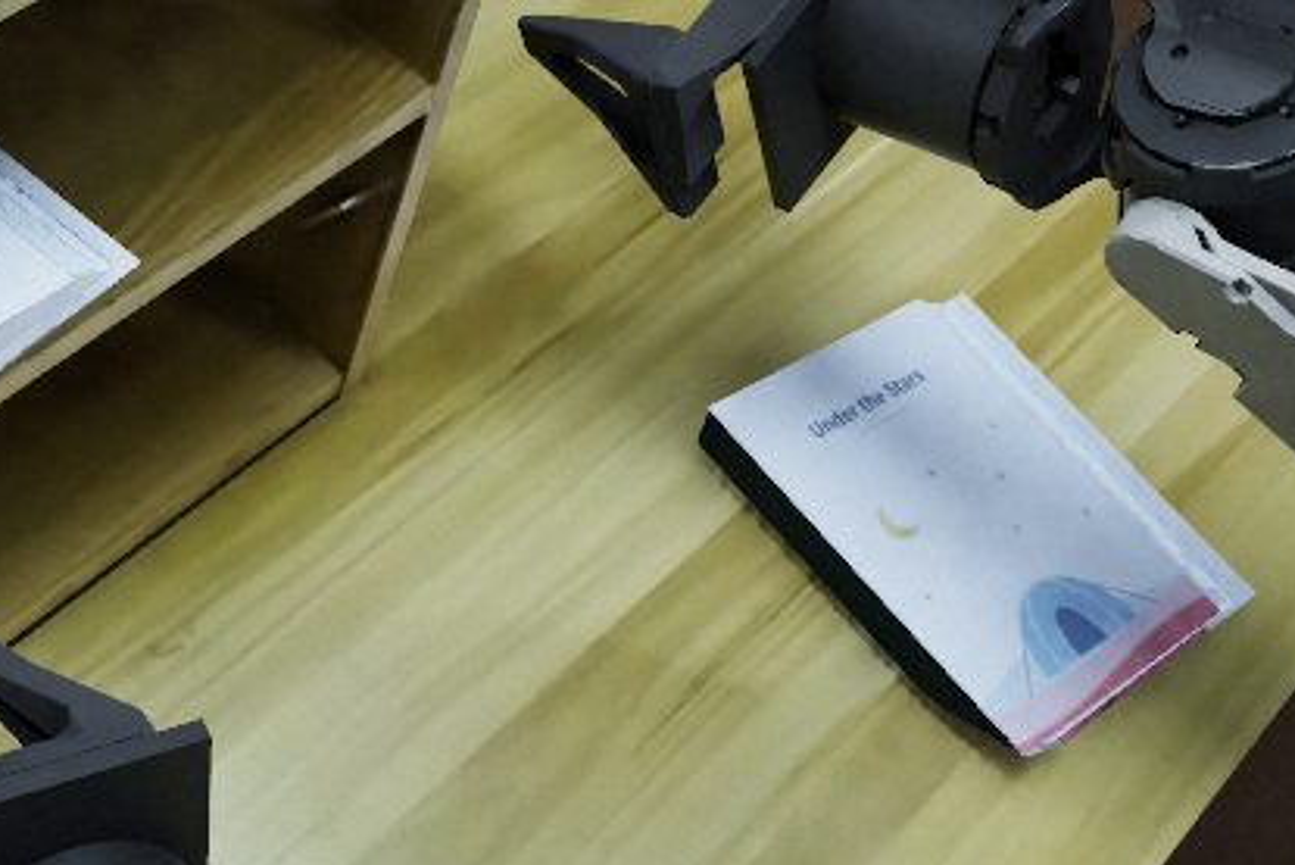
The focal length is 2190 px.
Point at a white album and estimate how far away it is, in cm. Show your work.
Position in the image: (1034, 551)
Edges: (824, 349), (1130, 690)
Apparent span = √((1130 − 824)² + (690 − 349)²) = 458 px
Physical span ≈ 18.5 cm
Distance = focal length × physical span ÷ apparent span = 2190 × 18.5 ÷ 458 = 88.5 cm
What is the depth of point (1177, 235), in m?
0.584
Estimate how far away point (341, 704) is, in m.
0.793
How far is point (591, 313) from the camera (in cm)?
91.7
